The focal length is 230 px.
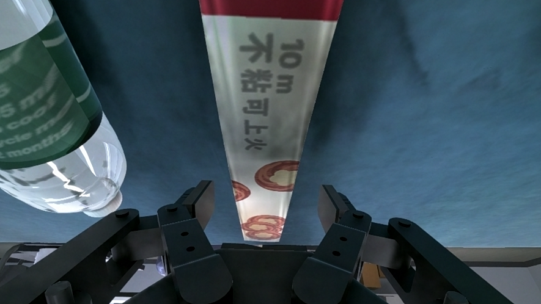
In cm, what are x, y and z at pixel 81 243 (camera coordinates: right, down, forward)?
(-6.4, 3.1, 7.9)

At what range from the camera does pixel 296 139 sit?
4.55 inches

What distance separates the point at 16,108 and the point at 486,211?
410mm

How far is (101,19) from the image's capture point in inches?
4.51

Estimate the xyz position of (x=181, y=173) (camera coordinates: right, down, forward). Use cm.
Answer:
(-8.6, 2.1, 22.7)

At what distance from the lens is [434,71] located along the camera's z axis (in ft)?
0.420

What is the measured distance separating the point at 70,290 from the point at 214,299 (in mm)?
43

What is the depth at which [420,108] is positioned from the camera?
0.491 feet

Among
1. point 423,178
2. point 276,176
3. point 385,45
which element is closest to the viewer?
point 385,45

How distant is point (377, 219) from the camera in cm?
30.5

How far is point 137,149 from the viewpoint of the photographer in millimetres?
199

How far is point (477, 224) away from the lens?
0.309m

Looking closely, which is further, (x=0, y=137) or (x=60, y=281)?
(x=0, y=137)

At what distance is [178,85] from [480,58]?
0.167 metres

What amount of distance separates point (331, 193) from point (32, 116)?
14.0 cm

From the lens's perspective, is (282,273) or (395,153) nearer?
(282,273)

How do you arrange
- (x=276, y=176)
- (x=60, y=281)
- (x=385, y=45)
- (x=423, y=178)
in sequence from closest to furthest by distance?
1. (x=60, y=281)
2. (x=385, y=45)
3. (x=276, y=176)
4. (x=423, y=178)

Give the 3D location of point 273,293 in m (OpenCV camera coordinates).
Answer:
(0.001, 0.039, 0.062)

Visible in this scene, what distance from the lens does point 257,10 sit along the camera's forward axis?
7.0 cm

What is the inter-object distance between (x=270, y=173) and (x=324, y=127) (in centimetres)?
5.6

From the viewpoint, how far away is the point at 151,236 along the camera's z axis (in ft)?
0.322

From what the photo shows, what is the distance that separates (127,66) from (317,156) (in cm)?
14.5
